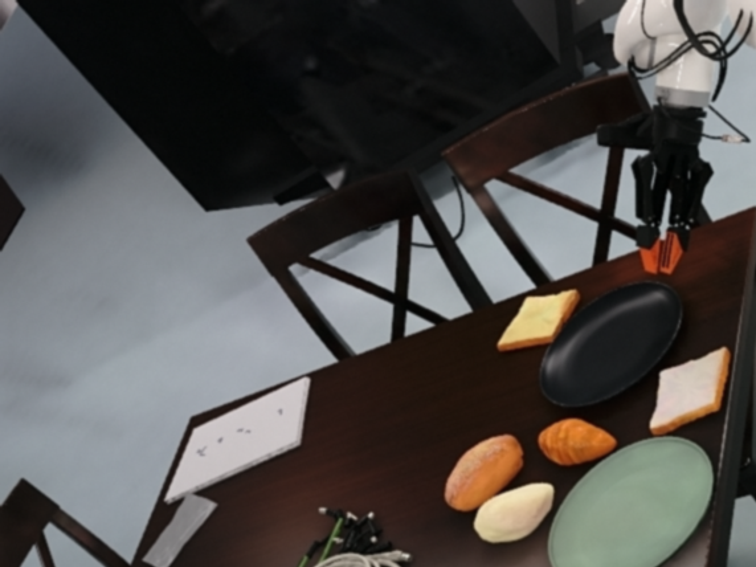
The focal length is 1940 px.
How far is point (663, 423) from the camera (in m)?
2.76
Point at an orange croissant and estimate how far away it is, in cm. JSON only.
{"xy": [581, 437], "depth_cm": 280.8}
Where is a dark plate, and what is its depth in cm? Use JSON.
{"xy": [579, 371], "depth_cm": 299.3}
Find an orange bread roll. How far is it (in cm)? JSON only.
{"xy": [481, 486], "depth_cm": 288.7}
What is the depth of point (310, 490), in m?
3.23
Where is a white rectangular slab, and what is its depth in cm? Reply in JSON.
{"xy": [209, 463], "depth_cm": 348.0}
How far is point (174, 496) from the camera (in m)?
3.47
